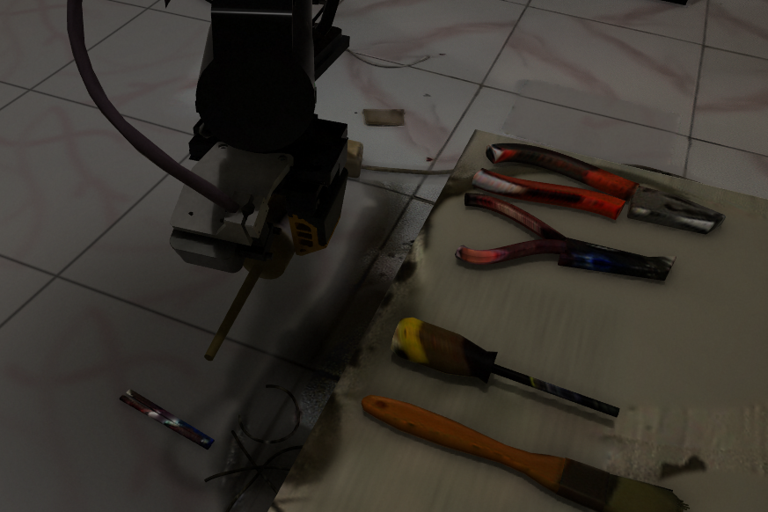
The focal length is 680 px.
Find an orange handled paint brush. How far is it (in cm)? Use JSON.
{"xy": [607, 498], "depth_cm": 37.1}
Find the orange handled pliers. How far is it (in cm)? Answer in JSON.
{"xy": [669, 207], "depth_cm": 56.5}
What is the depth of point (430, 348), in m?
0.431
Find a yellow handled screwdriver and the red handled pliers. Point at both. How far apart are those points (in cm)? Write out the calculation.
Yellow handled screwdriver: pixel (409, 341), depth ≈ 43.5 cm
Red handled pliers: pixel (644, 266), depth ≈ 51.0 cm
Offset in the image plane ≈ 19.2 cm
Depth offset = 51.0 − 43.5 = 7.5 cm
Total distance = √(offset in the image plane² + depth offset²) = √(19.2² + 7.5²) = 20.6 cm
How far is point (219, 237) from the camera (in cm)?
39.6
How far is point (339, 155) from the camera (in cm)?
43.2
